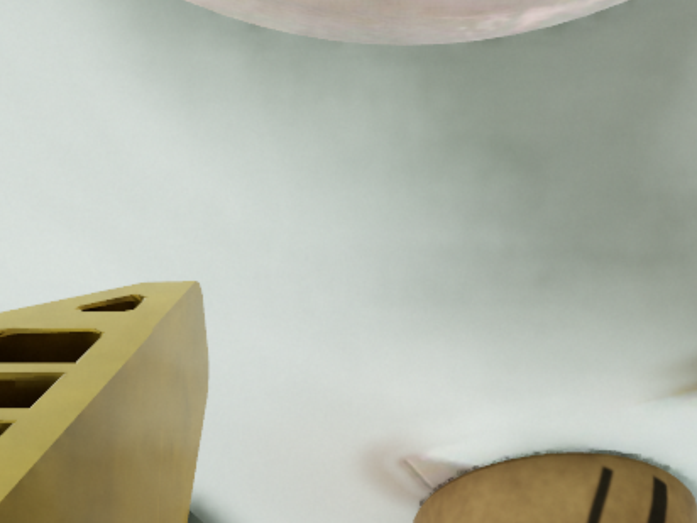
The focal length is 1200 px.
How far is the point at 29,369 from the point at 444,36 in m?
0.079

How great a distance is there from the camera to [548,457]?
263 mm

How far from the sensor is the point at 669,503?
0.264m

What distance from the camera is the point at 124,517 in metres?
0.101

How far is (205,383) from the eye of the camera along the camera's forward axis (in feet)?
0.438

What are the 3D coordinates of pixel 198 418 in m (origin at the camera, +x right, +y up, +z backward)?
(-0.016, -0.017, -0.131)

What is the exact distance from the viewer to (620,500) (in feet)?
0.847

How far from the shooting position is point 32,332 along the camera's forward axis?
10.9 centimetres

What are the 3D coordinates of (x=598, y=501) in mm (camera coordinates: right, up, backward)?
(53, -51, -257)

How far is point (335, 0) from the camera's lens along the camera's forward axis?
0.474 ft

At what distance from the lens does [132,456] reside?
4.03 inches

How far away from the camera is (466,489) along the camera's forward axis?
0.268m

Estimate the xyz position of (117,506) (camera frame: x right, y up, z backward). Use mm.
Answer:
(-18, -20, -98)
